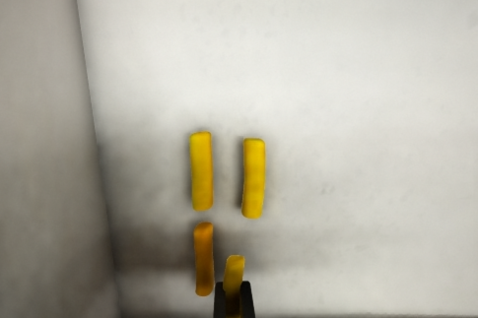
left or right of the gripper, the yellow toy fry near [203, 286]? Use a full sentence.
The lateral correction needed for the yellow toy fry near [203, 286] is to the left.
